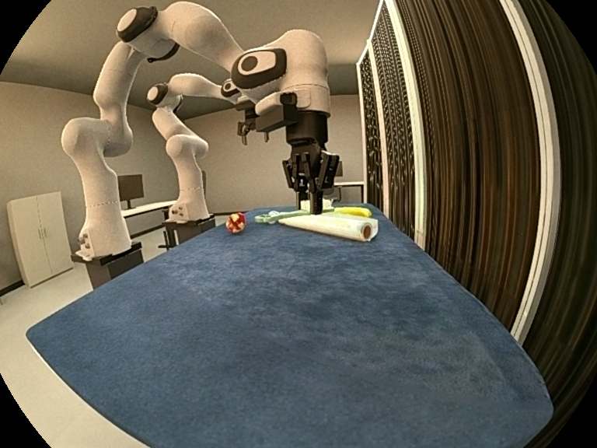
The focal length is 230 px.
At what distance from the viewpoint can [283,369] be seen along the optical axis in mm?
172

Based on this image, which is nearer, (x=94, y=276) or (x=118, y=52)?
(x=118, y=52)

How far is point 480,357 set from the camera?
0.137 metres

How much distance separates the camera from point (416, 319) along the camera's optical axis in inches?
8.63

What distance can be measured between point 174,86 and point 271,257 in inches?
37.94

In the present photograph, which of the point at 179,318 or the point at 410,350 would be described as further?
the point at 179,318

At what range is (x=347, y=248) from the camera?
1.602ft

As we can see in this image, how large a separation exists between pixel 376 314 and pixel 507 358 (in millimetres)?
158

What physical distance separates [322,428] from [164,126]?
3.801 ft

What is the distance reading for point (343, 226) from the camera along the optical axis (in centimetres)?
55.9

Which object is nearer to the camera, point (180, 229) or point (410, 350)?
point (410, 350)

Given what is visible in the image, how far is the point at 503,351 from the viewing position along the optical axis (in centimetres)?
13.1

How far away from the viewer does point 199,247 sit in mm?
565

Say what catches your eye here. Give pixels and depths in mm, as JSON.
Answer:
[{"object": "white paper roll", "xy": [368, 230], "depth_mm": 546}, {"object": "green brush", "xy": [264, 218], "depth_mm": 346}]

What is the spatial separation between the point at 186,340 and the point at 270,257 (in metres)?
0.271

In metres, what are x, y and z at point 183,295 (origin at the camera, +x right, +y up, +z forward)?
(-0.174, -0.109, 0.308)

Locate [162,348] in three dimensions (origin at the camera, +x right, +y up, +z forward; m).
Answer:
(-0.144, -0.132, 0.188)

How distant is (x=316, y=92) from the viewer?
13.10 inches
